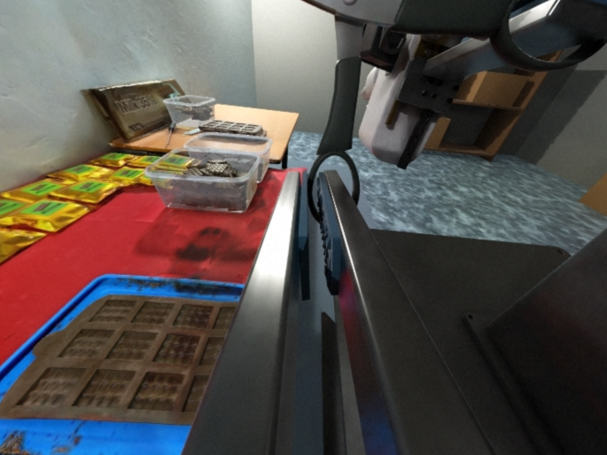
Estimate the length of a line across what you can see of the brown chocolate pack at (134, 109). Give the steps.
Real size: about 16.8 cm
Opposite edges: (131, 83), (138, 136)
Size in pixels = sqrt((138 - 131)^2 + (136 - 83)^2) = 53 px
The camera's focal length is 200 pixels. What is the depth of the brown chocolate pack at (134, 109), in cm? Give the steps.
Depth = focal length * real size / size in pixels = 200 * 16.8 / 53 = 63.4 cm
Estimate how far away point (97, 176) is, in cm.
48.3
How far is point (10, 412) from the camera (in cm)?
16.7
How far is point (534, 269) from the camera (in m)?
0.423
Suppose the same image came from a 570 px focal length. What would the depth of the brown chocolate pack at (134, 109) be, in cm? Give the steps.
Depth = focal length * real size / size in pixels = 570 * 16.8 / 53 = 180.7 cm
